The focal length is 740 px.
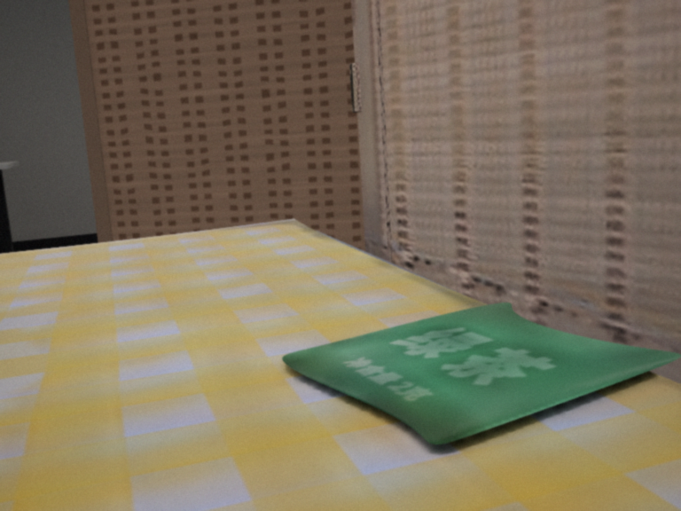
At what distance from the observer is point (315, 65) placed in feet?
3.608

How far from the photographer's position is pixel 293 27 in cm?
109.4

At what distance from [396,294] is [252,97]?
81.9cm

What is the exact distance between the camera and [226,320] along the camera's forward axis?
347 mm

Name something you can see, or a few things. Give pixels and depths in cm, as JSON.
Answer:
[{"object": "green flat packet", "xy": [442, 377], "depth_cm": 23.8}]

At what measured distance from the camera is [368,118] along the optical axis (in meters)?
0.657

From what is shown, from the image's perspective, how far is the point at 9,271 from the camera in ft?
1.706

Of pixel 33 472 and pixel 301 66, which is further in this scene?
pixel 301 66

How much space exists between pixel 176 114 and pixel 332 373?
98.1cm

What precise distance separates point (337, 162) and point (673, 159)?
701 mm

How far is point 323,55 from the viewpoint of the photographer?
1.094 m

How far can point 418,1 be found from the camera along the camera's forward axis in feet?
1.962

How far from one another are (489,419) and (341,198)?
3.099ft

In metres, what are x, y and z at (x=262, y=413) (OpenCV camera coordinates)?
(-0.024, 0.049, 0.231)

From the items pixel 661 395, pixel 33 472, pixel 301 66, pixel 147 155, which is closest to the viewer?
pixel 33 472

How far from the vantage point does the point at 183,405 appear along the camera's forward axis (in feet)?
0.797

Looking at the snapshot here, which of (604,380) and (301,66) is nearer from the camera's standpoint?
(604,380)

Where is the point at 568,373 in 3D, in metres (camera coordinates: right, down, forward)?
(0.073, 0.037, 0.235)
